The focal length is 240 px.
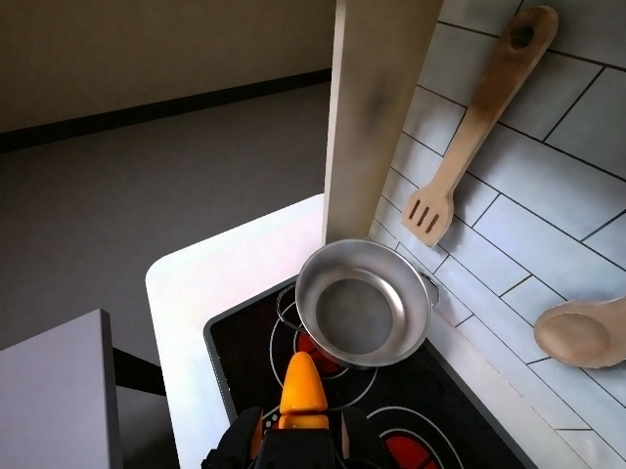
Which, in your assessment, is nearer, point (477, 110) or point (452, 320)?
point (477, 110)

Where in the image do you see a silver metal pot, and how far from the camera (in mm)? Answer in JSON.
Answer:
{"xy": [370, 313], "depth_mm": 256}

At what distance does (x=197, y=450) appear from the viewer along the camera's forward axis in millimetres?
189

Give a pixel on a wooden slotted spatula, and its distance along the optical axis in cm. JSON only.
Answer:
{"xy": [502, 70], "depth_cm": 12.1}

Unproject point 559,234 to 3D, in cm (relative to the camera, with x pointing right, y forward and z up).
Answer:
(14.9, 14.5, 0.0)

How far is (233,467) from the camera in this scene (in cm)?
11.2

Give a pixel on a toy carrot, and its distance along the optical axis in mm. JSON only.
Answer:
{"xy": [295, 387], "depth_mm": 184}

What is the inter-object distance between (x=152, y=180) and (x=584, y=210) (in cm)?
152.4

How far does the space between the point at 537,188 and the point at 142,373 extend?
2.075 ft

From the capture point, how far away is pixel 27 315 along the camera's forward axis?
80.6 cm

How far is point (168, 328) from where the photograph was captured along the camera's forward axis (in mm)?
248

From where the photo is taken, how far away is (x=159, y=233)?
3.397 feet

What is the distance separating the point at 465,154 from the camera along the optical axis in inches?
6.00

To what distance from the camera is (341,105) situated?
0.532ft

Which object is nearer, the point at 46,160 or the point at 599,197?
the point at 599,197

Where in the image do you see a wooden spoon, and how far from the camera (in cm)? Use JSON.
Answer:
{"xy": [582, 330], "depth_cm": 13.7}

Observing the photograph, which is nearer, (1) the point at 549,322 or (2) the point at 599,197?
(2) the point at 599,197

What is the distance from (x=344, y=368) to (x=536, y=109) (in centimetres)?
23.3

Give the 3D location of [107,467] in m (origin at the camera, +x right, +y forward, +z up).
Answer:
(-0.228, 0.266, -0.258)

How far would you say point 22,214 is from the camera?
1.092 metres

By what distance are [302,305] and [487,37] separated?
0.801 ft
